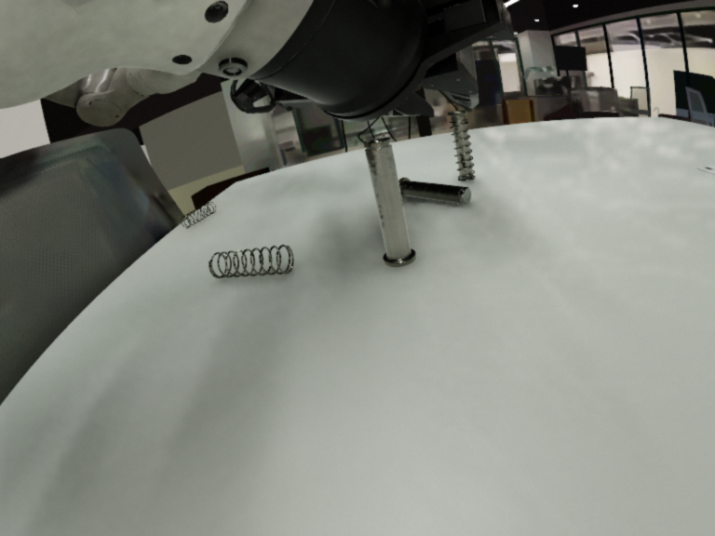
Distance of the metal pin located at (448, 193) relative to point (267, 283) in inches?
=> Best guess: 5.1 inches.
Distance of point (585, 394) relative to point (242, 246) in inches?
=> Best guess: 9.0 inches.
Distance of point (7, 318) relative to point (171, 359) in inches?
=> Best guess: 7.4 inches.
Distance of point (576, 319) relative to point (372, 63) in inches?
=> Best guess: 4.8 inches.
